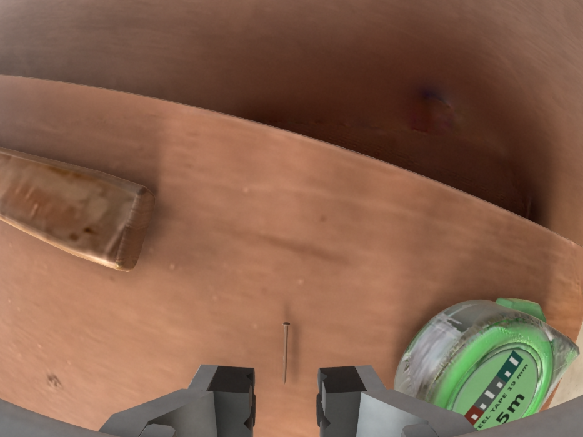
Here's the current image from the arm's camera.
Q1. up or down in the cam view to aim at the hammer near [65, 213]
Return JSON.
A1. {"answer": "up"}

Q2. up or down in the cam view to aim at the spot at pixel [487, 178]
Return JSON.
A2. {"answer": "up"}

Q3. up or down in the cam view to aim at the spot at pixel [161, 319]
Return JSON.
A3. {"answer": "up"}

Q4. up or down in the cam view to aim at the spot at pixel [64, 48]
Return JSON.
A4. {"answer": "up"}

Q5. State whether the hammer near [65, 213] appears left or right of the gripper. Return JSON.
A5. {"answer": "left"}

Q6. Left or right of the gripper: the spot at pixel [161, 319]? Return JSON.
A6. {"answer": "left"}

Q7. Could you tell me how far to the left or right the spot at pixel [487, 178] is from the fingers in centimetres? Round it. Return JSON. Use signs: + is right.
A7. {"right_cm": 11}

